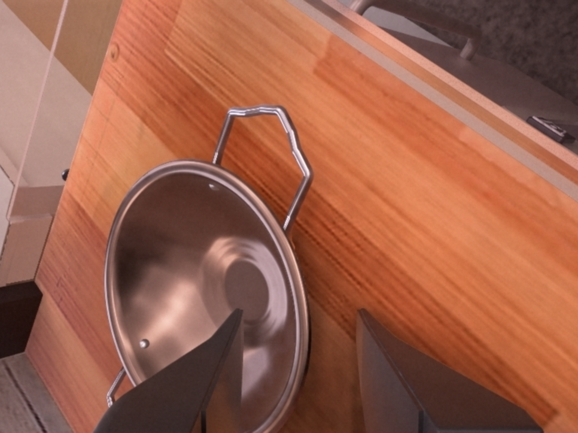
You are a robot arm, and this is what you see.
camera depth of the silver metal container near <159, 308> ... 235 mm
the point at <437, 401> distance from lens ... 121 mm
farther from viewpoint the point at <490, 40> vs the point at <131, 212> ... The point at <490, 40>
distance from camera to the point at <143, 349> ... 230 mm
